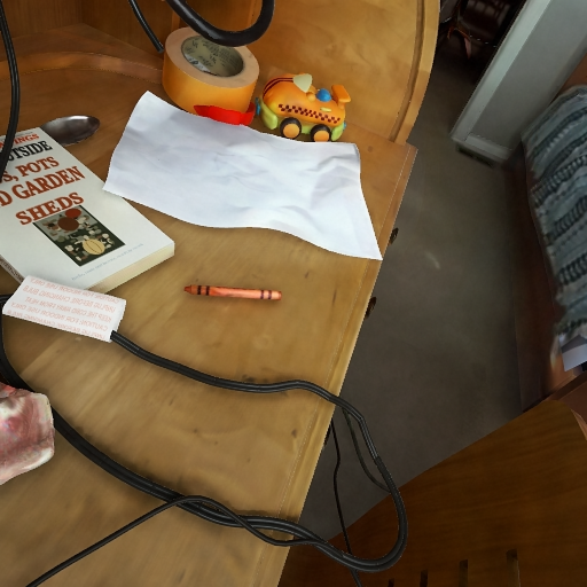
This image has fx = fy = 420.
Seen from the camera, the orange toy car located at column 295, row 94 lies at a depth of 535 millimeters.
The front-to-back separation from the point at column 257, row 544 back to the point at column 374, row 419 is 943 millimeters.
Relative to the camera, the orange crayon located at column 250, row 292 sits at a depth of 346 millimeters.
Comparing how far the black cable located at column 49, row 299 and the point at column 445, row 247 are from the camera, the nearer is the black cable located at column 49, row 299.
Along the camera's viewing axis, the point at column 373, row 502 is 1014 millimeters out.
Comparing the point at column 259, row 145 with the point at column 55, row 268, the nearer to the camera is the point at column 55, row 268.
The direct distance between the black cable located at column 49, row 299 and the orange toy car located at column 295, row 94 works out to 400 millimeters.
The distance between the lens and the point at column 112, row 120 is 475 millimeters.
